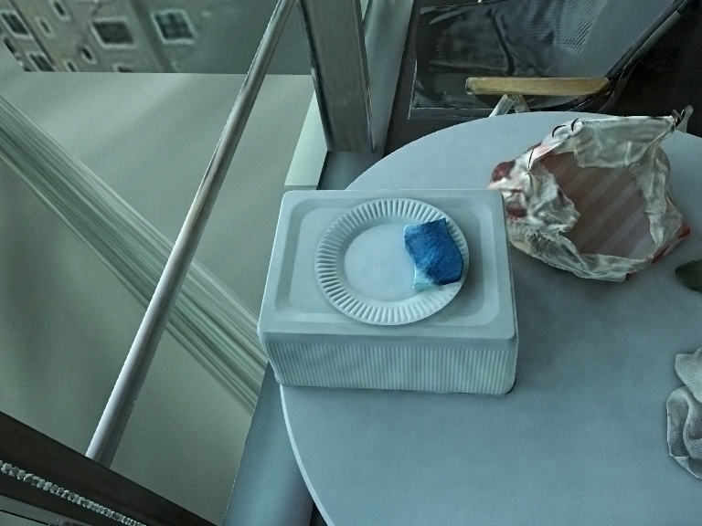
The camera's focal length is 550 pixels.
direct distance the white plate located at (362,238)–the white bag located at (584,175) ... 0.502 m
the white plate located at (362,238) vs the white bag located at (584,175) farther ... the white bag
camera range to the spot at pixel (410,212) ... 0.853 m
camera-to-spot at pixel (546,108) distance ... 1.618 m
